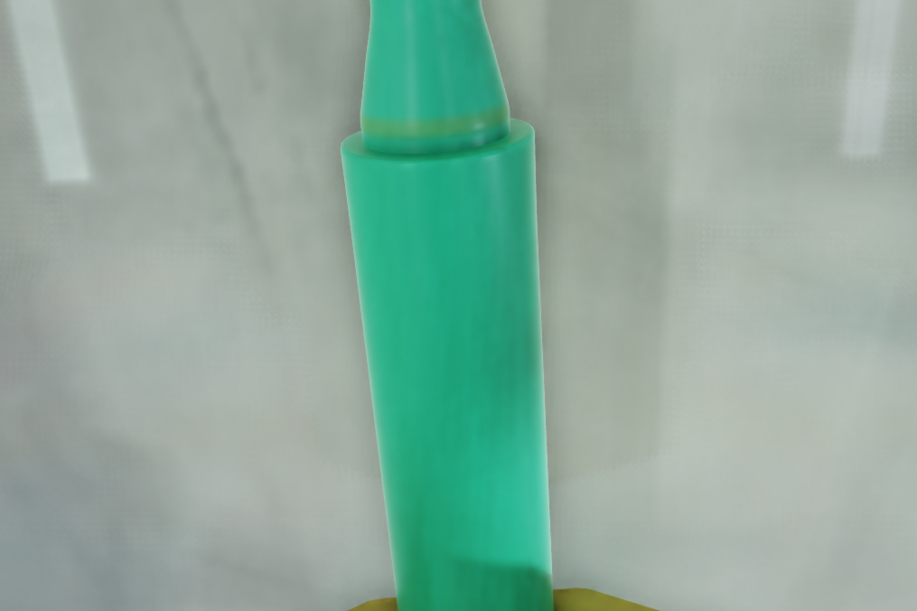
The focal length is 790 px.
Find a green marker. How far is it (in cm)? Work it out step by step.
Location: (472, 215)
Endpoints: (354, 257), (538, 250)
Size in pixels = √((538 - 354)² + (257 - 250)²) = 184 px
Real size ≈ 1.4 cm
Distance from the camera = focal length × real size / size in pixels = 790 × 1.4 / 184 = 6.0 cm
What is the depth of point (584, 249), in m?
0.091
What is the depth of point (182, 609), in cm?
11.1
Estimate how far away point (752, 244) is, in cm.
9.0
